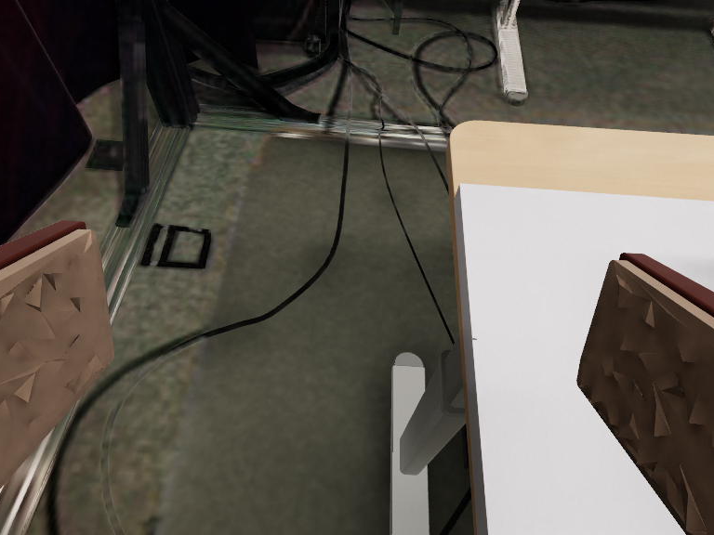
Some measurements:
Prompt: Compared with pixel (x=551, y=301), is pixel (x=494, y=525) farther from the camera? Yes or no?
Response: No.

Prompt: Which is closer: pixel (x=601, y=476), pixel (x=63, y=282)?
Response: Pixel (x=63, y=282).

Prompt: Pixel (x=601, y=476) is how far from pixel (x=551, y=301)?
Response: 101 millimetres.

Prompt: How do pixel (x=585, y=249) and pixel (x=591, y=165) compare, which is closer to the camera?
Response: Pixel (x=585, y=249).

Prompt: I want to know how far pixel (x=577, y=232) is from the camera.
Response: 321 millimetres.

